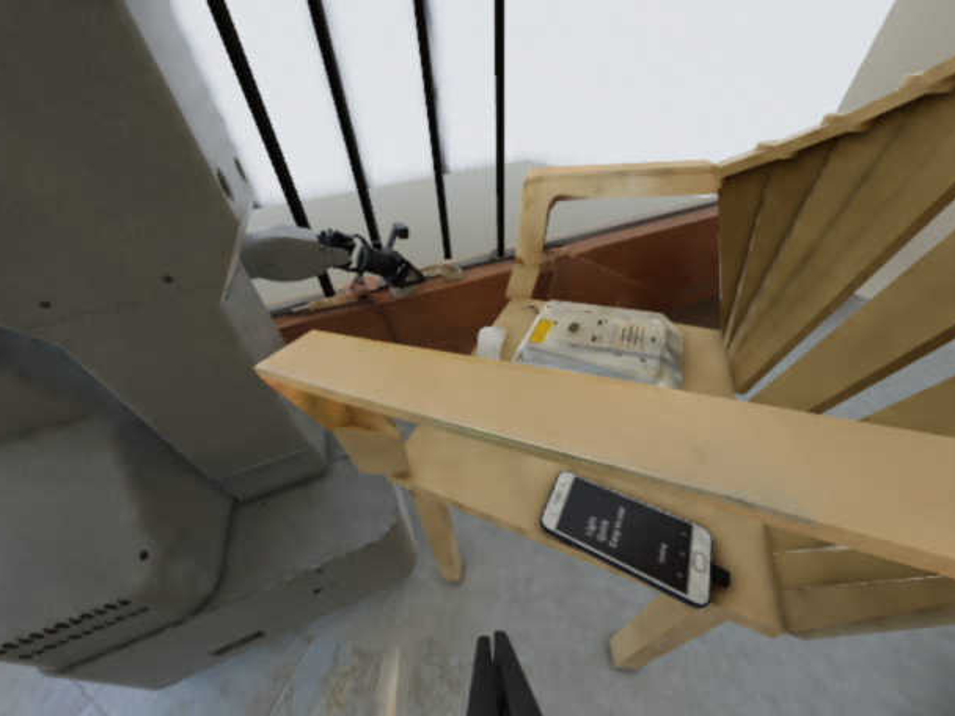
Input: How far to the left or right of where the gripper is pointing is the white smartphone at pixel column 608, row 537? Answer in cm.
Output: 13 cm to the right
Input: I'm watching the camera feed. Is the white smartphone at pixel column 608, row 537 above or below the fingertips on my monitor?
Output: above
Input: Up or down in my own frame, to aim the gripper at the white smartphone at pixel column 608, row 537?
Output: down
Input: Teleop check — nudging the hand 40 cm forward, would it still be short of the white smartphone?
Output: no
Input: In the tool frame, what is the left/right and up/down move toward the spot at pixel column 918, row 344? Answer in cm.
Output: 36 cm to the right and 6 cm up
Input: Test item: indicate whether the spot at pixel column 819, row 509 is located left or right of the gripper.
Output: right
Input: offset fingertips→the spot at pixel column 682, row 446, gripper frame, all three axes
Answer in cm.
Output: 7 cm to the right, 5 cm up and 3 cm forward
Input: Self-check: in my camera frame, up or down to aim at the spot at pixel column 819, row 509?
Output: up
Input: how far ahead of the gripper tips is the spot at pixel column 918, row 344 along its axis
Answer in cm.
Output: 18 cm
